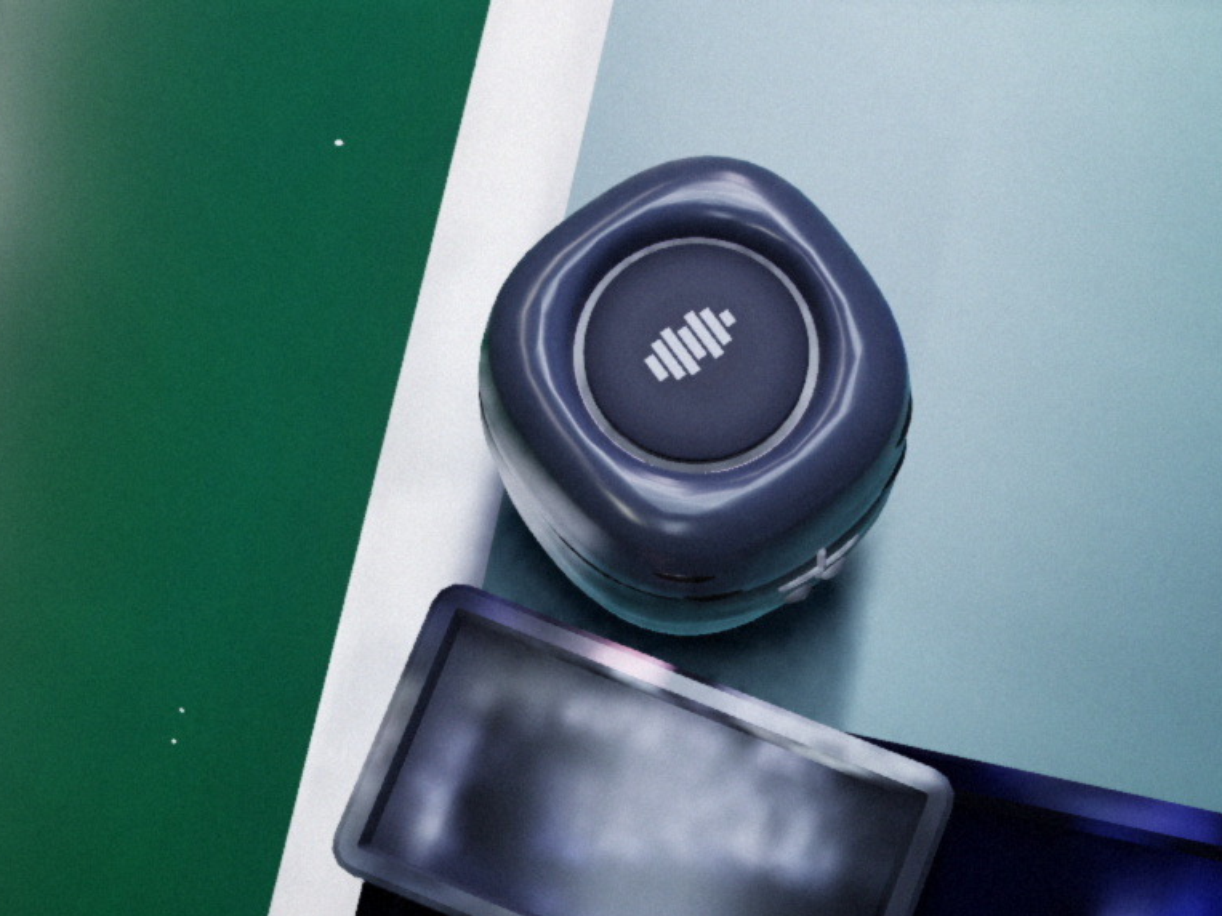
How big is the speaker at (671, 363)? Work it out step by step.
Real size ≈ 12.6 cm
Edges: (563, 219), (831, 576)
Size in pixels = sqrt((831 - 563)^2 + (576 - 219)^2) = 446 px
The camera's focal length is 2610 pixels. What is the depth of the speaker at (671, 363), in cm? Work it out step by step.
Depth = focal length * real size / size in pixels = 2610 * 12.6 / 446 = 73.7 cm
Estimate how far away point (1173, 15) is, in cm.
86.1
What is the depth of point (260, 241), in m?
0.857
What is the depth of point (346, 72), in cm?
87.0
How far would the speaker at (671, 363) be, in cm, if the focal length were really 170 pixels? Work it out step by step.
Depth = focal length * real size / size in pixels = 170 * 12.6 / 446 = 4.8 cm
